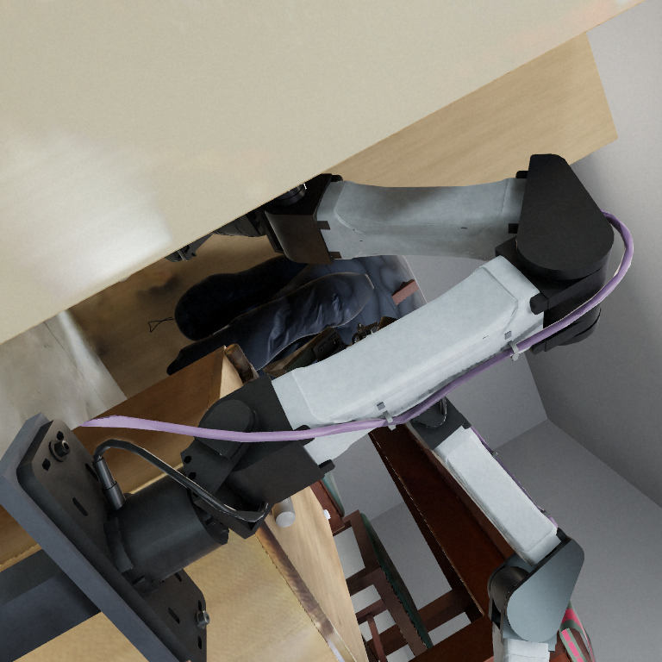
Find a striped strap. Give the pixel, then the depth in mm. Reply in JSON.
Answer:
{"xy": [569, 615], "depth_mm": 880}

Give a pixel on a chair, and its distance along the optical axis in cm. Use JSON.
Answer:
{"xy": [404, 617], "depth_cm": 179.1}

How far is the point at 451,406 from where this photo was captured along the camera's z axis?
0.674 meters

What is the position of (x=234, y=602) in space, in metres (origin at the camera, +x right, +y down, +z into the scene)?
(-0.105, 0.295, 0.586)

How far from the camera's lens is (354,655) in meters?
0.641

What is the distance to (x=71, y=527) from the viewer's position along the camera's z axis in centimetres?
32.6

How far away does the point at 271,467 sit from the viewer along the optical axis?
14.33 inches

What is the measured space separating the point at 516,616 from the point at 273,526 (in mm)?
301

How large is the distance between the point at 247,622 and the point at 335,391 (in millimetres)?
369

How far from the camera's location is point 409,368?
1.222 ft

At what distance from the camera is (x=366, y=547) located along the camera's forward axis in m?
1.902

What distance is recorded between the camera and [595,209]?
0.383 metres

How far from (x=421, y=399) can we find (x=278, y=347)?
0.782 metres

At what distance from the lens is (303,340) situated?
4.011 ft

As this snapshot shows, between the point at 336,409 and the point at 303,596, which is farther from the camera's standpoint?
the point at 303,596

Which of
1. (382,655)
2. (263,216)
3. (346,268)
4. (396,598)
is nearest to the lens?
(263,216)

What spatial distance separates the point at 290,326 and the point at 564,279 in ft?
2.652

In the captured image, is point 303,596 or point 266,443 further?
point 303,596

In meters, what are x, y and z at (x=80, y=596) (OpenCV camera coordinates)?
(-0.167, 0.177, 0.358)
